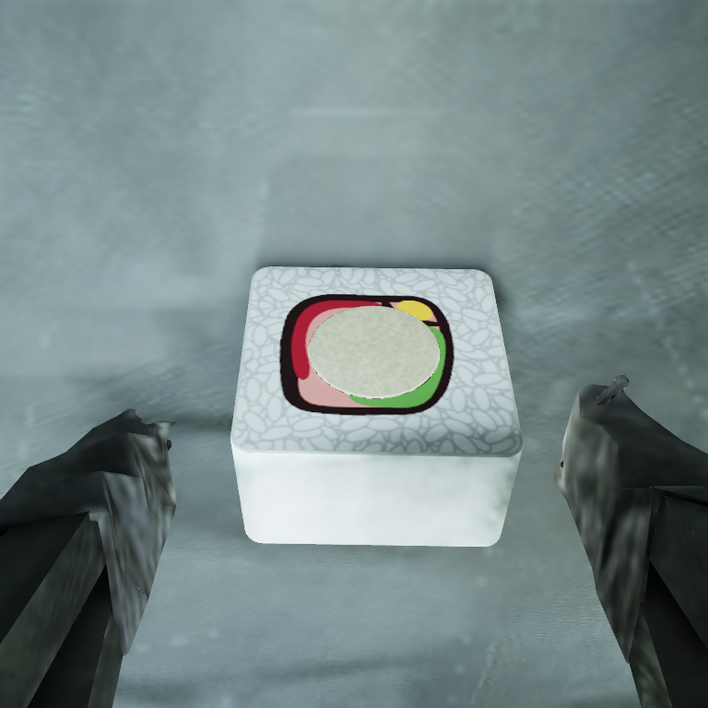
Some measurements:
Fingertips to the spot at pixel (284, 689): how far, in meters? Approximately 0.159 meters.
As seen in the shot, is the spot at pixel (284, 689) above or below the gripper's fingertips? Below.
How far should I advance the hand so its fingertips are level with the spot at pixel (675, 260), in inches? Approximately 0.8 inches.
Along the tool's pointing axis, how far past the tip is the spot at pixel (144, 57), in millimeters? Approximately 11 millimeters.
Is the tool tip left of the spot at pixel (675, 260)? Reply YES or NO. YES.
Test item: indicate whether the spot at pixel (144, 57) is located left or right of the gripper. Left.
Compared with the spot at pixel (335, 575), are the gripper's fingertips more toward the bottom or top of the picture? Top.
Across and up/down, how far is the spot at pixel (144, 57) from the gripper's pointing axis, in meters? Left 0.029 meters, up 0.049 meters.
